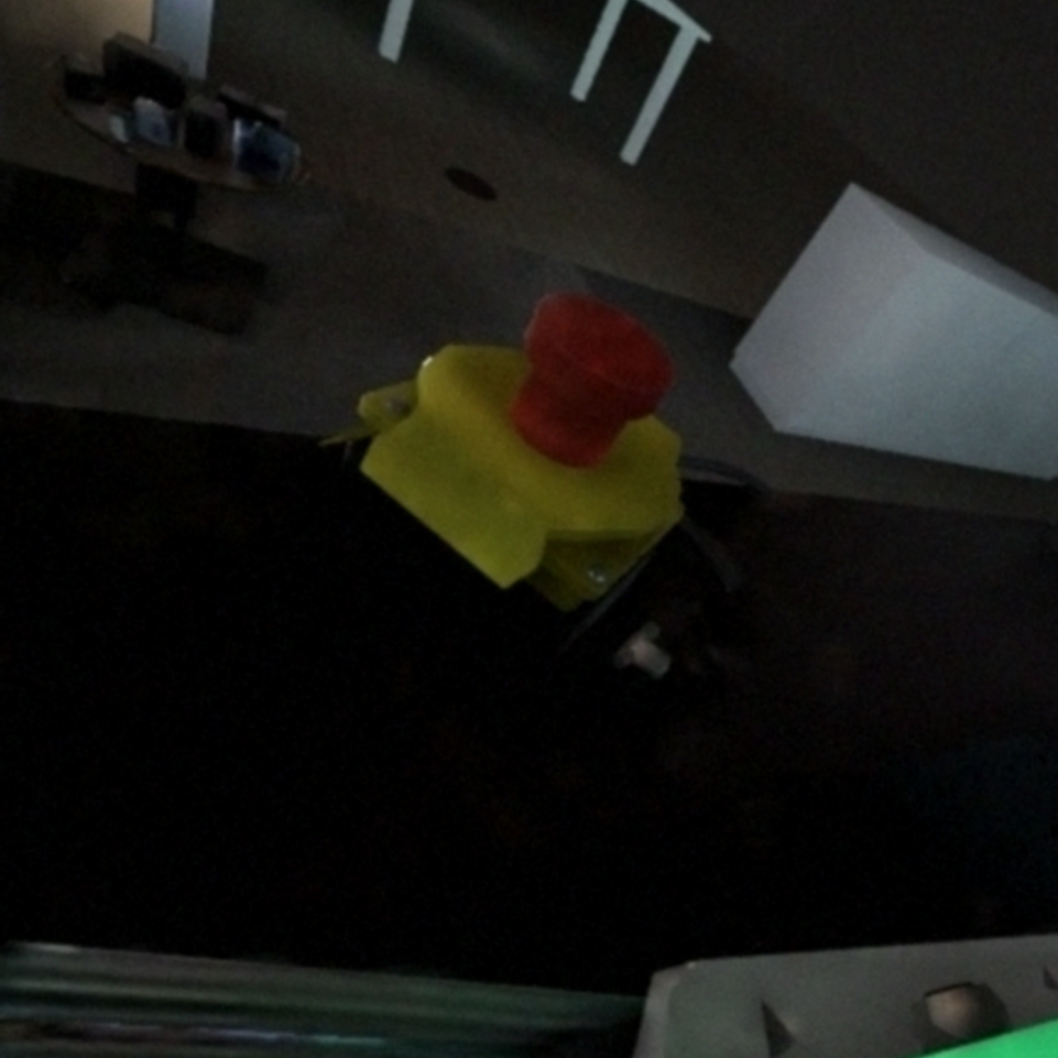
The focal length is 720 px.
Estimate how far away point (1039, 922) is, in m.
0.228
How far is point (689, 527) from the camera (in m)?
0.292
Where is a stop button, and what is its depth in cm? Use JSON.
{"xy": [444, 486], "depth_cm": 17.6}
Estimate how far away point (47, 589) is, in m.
0.163
